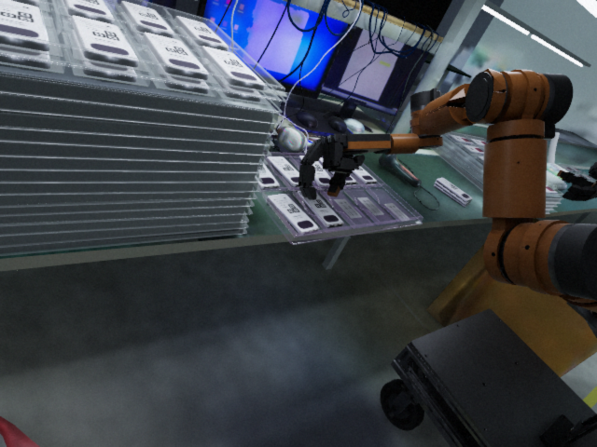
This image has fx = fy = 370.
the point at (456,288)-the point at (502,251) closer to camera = The point at (502,251).
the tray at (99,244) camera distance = 60.6 cm.
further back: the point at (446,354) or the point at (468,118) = The point at (446,354).
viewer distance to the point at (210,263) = 170.5 cm.
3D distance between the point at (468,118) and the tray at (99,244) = 73.0 cm.
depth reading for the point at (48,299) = 128.7 cm.
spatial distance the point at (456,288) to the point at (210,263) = 123.3 cm.
